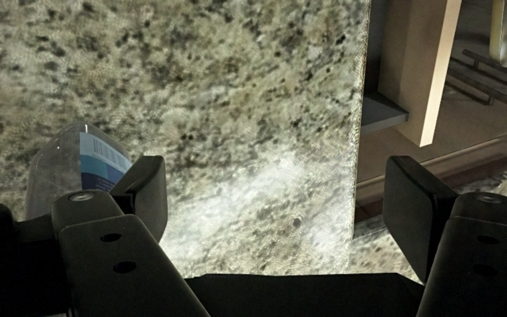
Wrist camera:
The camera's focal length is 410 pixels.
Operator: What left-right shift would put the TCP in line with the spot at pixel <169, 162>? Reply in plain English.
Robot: I need to move sideways to line up with the spot at pixel <169, 162>, and the move is 7.5cm left.
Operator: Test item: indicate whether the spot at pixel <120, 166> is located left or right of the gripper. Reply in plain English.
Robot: Relative to the gripper, the spot at pixel <120, 166> is on the left.
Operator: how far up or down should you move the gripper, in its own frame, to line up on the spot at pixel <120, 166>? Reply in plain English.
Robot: The up/down offset of the spot at pixel <120, 166> from the tool axis, in the gripper's frame, is 3.6cm down.
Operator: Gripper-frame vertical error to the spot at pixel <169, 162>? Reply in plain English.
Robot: The up/down offset of the spot at pixel <169, 162> from the tool axis, in gripper coordinates, is 5.1cm down.
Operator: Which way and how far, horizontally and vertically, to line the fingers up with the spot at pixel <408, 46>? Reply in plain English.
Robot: The end effector points straight at the spot at pixel <408, 46> after shifting 17.1cm right and 3.8cm up.
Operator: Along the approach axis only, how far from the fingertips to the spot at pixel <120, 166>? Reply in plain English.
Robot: Depth-wise, along the approach, the spot at pixel <120, 166> lies in front of the fingers by 13.5cm.
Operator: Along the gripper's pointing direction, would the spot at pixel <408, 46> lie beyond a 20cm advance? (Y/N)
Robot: Y
